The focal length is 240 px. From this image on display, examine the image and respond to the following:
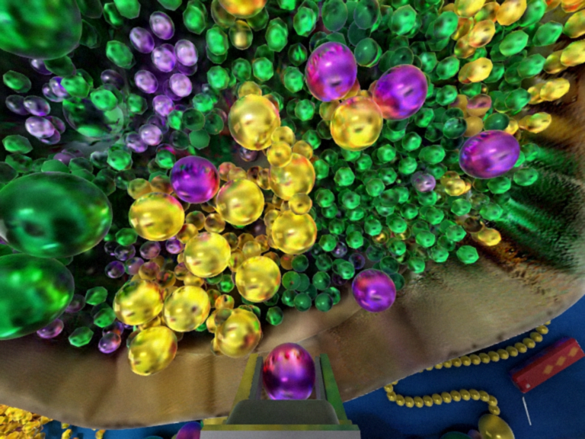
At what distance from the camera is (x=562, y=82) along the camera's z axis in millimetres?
154

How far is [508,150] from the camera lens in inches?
5.31

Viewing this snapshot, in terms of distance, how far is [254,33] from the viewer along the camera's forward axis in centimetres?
15.8

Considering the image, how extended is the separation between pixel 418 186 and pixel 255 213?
12.1 cm

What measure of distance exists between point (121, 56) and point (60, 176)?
0.261 ft

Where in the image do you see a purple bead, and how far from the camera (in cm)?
[298,375], 11.9 cm

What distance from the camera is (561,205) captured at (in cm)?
15.4

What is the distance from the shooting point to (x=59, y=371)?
161 millimetres

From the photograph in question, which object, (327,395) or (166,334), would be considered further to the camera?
(166,334)

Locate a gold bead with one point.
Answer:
[200,254]

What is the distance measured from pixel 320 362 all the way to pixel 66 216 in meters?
0.154

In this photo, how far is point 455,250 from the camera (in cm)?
20.7

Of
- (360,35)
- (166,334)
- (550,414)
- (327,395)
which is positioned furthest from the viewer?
(550,414)

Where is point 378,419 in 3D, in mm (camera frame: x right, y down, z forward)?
(97, 227, 270)

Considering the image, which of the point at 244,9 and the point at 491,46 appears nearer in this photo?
the point at 244,9

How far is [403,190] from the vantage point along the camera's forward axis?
186 millimetres

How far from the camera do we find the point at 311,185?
0.145m

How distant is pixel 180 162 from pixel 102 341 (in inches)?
5.86

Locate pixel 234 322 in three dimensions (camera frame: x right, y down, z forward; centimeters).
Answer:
(-3.6, 6.4, 14.8)
